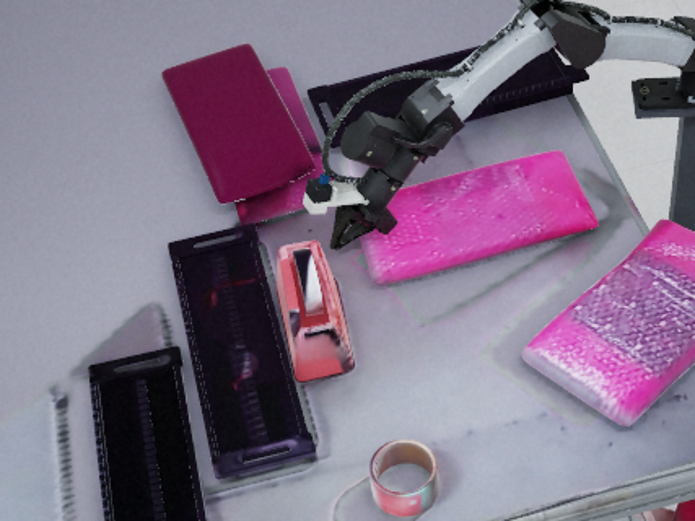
**I want to know how far the white tape roll located at (305, 275) is from the camera. I need it in m.**
The depth is 1.98 m.

**Let me know the depth of the black rack located at (262, 398). I need it in m.**
I'd estimate 1.96 m.

**What's the range from the camera to the surface at (285, 328) (m)?**
About 2.06 m.

